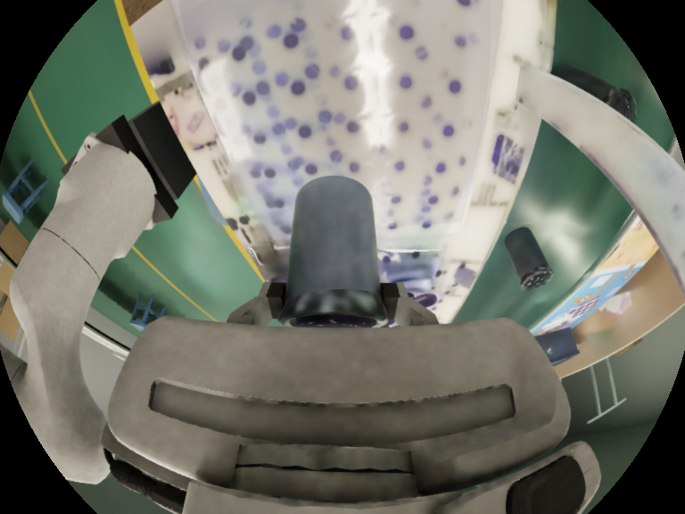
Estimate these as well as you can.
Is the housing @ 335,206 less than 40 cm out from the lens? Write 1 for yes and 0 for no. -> 1
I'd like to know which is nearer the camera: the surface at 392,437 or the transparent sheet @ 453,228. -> the surface at 392,437
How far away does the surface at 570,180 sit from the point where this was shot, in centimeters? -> about 25.6 cm
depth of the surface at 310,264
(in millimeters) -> about 132 mm
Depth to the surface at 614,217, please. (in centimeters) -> about 29.1 cm
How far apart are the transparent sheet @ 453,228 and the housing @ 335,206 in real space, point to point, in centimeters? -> about 24.8 cm
